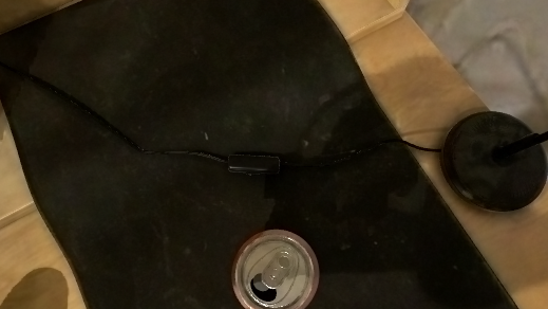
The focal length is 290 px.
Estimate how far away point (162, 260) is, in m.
0.31
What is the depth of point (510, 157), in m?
0.32
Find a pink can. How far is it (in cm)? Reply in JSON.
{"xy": [270, 267], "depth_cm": 20.0}
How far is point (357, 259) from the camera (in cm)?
31.5
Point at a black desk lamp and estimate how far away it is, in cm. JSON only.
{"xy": [516, 170], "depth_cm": 32.2}
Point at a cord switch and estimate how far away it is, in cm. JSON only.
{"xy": [247, 162], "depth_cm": 32.0}
